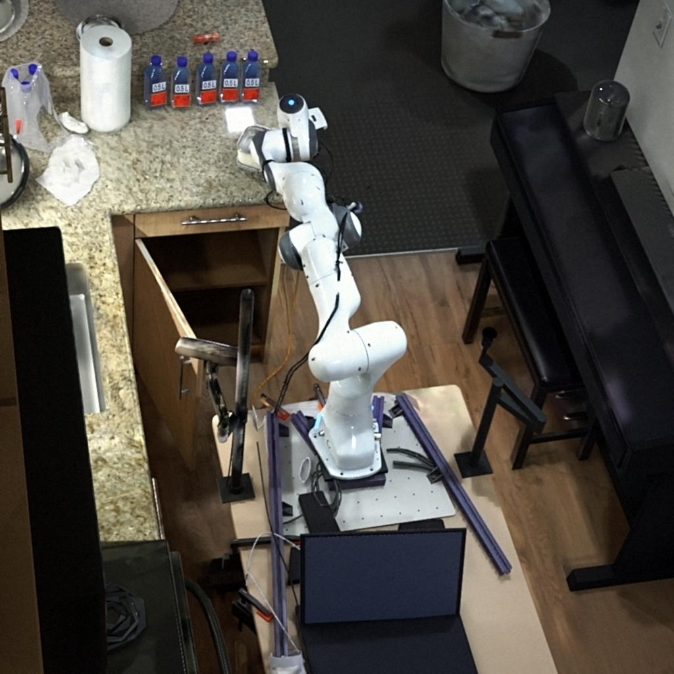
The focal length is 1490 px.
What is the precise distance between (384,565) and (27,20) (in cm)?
209.8

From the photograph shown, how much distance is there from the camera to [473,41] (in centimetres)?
586.3

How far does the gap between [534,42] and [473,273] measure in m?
1.101

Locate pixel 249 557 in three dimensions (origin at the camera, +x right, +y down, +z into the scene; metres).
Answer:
(-0.218, 0.553, 3.732)

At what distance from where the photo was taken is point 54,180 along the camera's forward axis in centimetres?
428.8

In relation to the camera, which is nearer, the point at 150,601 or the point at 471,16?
the point at 150,601

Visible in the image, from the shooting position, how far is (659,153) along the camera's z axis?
15.345 ft

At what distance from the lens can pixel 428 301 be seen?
5311 mm

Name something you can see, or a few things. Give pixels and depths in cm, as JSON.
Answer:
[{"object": "white paper towel roll", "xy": [112, 73], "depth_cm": 427.1}, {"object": "white crumpled paper towel", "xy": [59, 166], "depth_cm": 432.5}, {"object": "wooden cabinet door", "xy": [151, 357], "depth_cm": 461.9}, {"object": "plastic wrapped bottles", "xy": [25, 129], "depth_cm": 433.5}, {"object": "water bottle", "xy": [156, 101], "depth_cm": 450.2}]

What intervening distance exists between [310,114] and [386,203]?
1447 mm

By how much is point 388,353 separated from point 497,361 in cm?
156.4

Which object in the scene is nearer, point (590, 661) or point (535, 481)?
point (590, 661)

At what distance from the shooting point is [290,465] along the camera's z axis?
390.9 cm

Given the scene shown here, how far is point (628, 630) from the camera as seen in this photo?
14.915 ft

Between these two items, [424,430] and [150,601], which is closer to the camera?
[150,601]

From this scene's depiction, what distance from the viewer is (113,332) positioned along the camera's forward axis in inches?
155.92

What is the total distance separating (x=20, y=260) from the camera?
2608mm

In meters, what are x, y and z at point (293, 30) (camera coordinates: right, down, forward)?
(-0.179, -1.270, 6.183)
